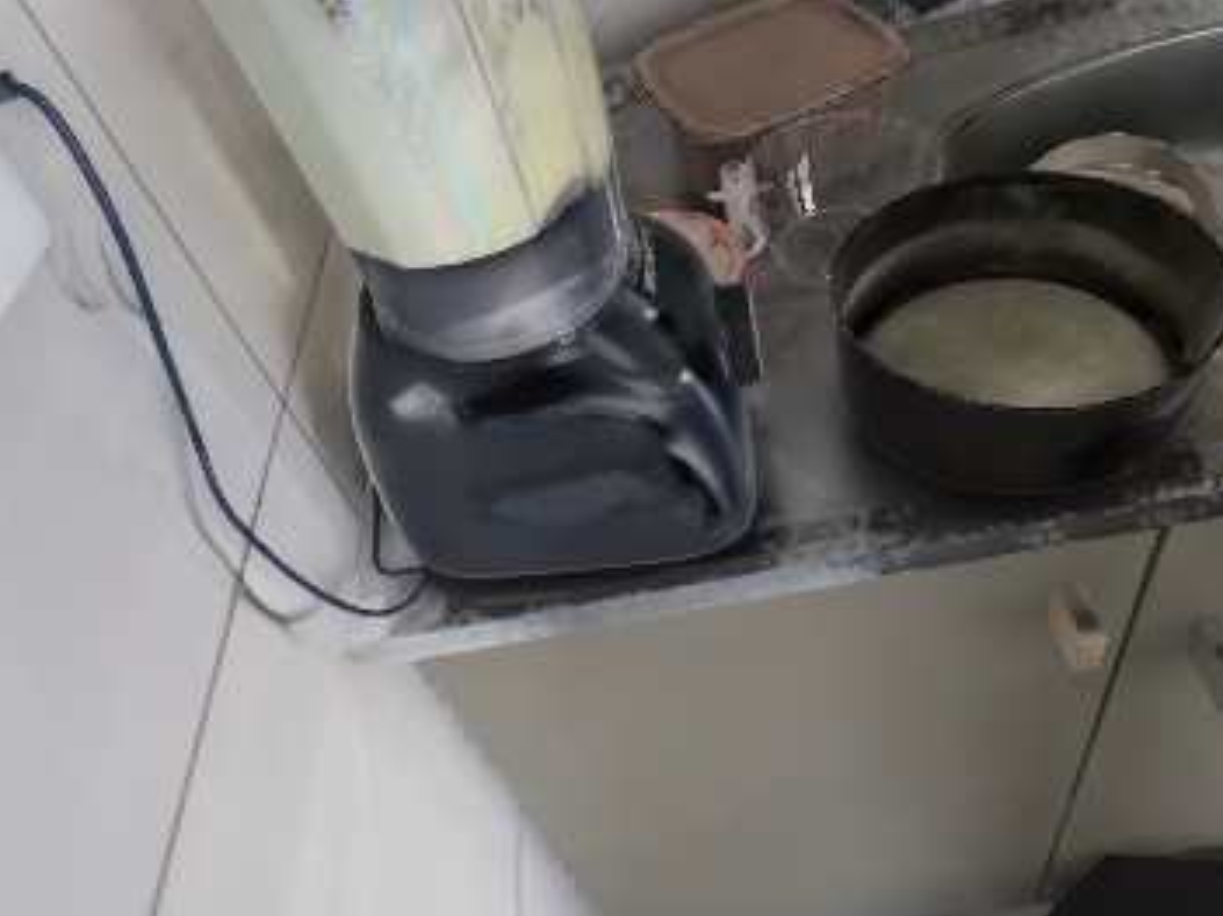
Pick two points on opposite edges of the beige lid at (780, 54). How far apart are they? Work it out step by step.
Actual size ≈ 16.8 cm
Edges: (658, 100), (880, 17)
Apparent size = √((880 − 658)² + (100 − 17)²) = 237 px
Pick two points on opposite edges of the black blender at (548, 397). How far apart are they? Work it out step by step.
Actual size ≈ 20.5 cm
Edges: (356, 425), (762, 367)
Apparent size = √((762 − 356)² + (425 − 367)²) = 410 px
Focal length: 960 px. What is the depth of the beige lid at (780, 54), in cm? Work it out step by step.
Depth = focal length × actual size ÷ apparent size = 960 × 16.8 ÷ 237 = 68.1 cm
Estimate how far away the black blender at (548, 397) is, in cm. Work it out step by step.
Depth = focal length × actual size ÷ apparent size = 960 × 20.5 ÷ 410 = 48.0 cm
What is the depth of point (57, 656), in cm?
32.2
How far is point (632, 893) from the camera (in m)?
0.939
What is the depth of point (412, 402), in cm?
44.7
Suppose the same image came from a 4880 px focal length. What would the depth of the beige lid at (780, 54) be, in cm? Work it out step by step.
Depth = focal length × actual size ÷ apparent size = 4880 × 16.8 ÷ 237 = 345.9 cm
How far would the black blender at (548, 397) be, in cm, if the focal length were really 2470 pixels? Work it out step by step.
Depth = focal length × actual size ÷ apparent size = 2470 × 20.5 ÷ 410 = 123.5 cm
